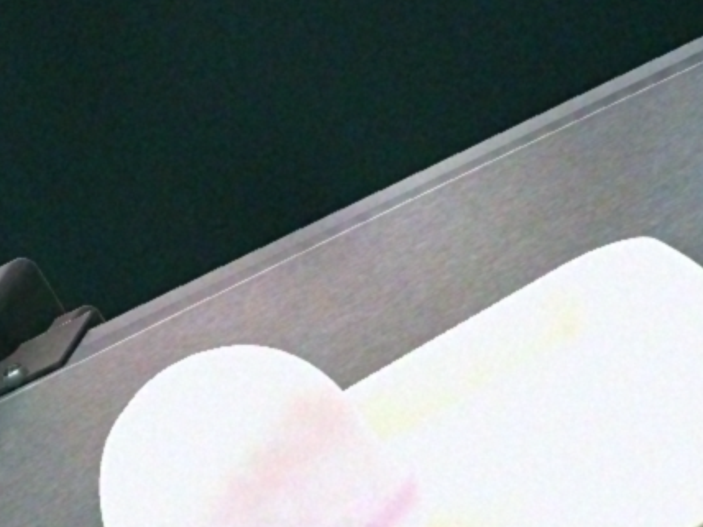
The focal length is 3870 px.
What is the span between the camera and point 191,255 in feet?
3.985

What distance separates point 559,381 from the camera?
2.022 feet

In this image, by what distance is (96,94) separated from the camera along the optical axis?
3.961 ft

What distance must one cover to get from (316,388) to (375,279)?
18.1cm

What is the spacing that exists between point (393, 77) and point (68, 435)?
489 millimetres

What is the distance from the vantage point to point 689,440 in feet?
1.824

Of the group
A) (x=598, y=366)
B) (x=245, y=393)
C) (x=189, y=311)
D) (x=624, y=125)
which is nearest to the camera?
(x=245, y=393)

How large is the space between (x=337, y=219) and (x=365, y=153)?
16.85 inches

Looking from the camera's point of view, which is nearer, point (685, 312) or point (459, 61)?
point (685, 312)

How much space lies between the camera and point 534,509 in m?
0.569

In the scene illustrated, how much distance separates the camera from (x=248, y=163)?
1219mm

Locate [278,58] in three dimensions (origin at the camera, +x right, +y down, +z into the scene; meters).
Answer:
(-0.023, -0.065, 1.222)

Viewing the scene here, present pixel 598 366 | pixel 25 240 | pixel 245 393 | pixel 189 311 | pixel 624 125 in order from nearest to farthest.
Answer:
pixel 245 393 → pixel 598 366 → pixel 624 125 → pixel 189 311 → pixel 25 240

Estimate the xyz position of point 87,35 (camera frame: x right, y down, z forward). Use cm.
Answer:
(-8.2, -7.1, 120.7)

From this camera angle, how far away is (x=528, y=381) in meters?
0.624

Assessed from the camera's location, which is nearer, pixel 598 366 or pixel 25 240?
pixel 598 366

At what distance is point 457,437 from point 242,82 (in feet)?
1.998

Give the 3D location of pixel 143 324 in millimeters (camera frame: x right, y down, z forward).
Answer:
(-43, 13, 808)

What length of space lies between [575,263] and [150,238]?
0.589 metres

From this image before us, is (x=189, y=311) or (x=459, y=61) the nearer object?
(x=189, y=311)

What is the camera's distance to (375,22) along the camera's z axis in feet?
4.037

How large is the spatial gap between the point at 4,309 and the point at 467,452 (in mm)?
254

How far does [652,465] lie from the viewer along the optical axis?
55.9cm
